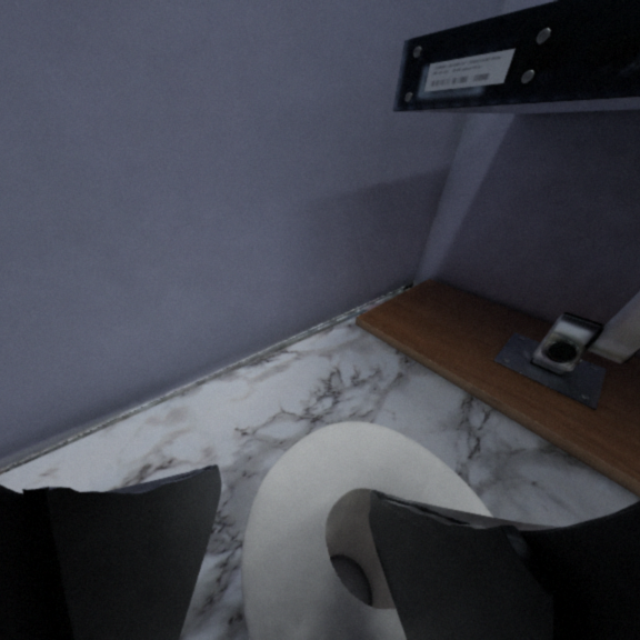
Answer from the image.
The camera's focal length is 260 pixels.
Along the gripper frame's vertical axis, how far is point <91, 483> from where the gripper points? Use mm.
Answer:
Move 112 mm down.
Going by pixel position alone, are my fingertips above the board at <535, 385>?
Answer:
No.
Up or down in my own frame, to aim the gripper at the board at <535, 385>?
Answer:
You'd move down.
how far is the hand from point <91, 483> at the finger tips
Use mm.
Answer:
Looks like 238 mm.
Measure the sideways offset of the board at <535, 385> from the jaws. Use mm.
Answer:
It comes to 287 mm to the right.
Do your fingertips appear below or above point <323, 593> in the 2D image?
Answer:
The fingertips appear above point <323, 593> in the 2D image.
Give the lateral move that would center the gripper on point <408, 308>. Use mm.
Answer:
197 mm to the right, roughly.
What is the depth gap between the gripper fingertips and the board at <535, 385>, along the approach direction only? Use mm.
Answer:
202 mm ahead.
